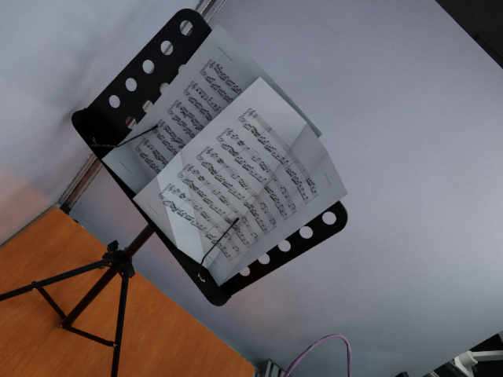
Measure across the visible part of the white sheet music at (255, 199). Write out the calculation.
True span ≈ 20.0 cm
Opposite edges: (196, 135), (288, 236)
Span in the image = sqrt((288 - 196)^2 + (236 - 135)^2) = 137 px
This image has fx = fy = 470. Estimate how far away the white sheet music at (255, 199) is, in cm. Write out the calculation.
Depth = focal length * true span / span in the image = 470 * 20.0 / 137 = 68.6 cm
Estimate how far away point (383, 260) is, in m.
1.166
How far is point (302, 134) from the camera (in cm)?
66.1
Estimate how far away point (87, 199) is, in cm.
126.9
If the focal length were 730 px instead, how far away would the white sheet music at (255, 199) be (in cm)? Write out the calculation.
Depth = focal length * true span / span in the image = 730 * 20.0 / 137 = 106.6 cm
